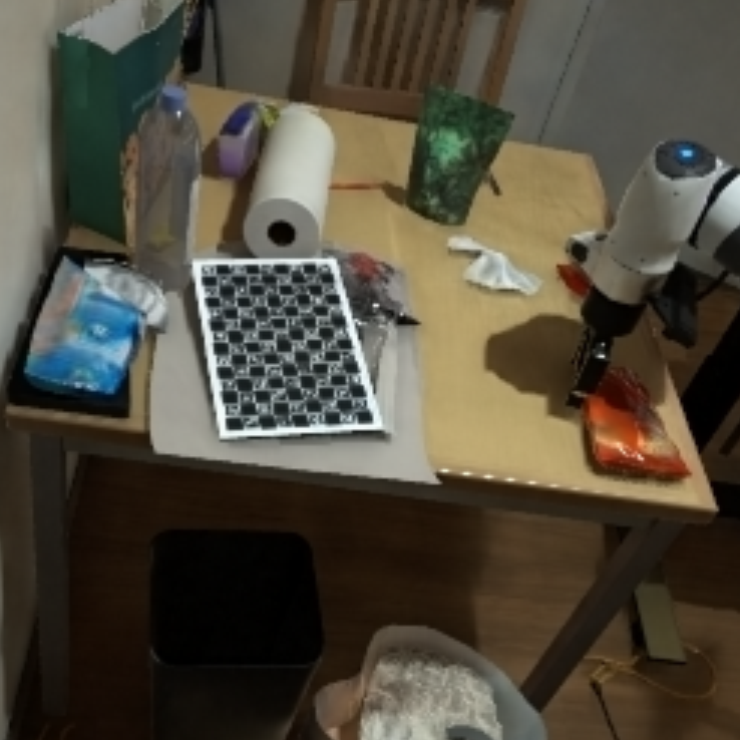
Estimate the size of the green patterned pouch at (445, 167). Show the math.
Real size ≈ 19.8 cm
Opposite edges: (426, 219), (472, 96)
Size in the image = √((472 − 426)² + (219 − 96)²) = 131 px
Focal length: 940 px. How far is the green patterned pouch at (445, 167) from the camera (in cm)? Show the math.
Depth = focal length × real size / size in the image = 940 × 19.8 / 131 = 142.1 cm
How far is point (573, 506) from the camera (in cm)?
118.2
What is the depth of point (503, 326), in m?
1.364
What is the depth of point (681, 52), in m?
2.643
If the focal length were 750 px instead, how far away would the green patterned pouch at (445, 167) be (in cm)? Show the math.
Depth = focal length × real size / size in the image = 750 × 19.8 / 131 = 113.4 cm
